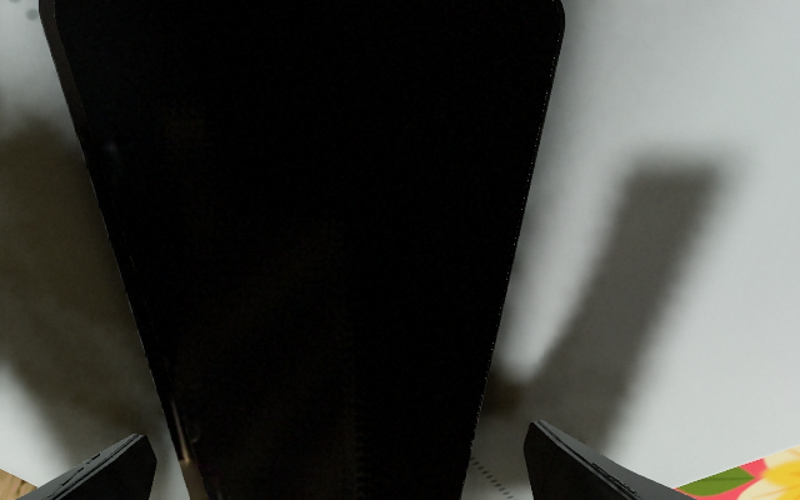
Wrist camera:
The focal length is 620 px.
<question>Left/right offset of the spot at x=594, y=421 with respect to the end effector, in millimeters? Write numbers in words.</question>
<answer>right by sixty-four millimetres</answer>
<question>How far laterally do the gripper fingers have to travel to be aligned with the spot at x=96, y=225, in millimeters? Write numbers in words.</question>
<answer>left by thirty-nine millimetres</answer>
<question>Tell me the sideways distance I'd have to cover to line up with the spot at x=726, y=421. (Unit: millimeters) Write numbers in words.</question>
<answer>right by one hundred one millimetres</answer>
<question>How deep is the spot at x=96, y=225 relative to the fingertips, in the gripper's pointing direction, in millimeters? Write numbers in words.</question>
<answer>six millimetres</answer>
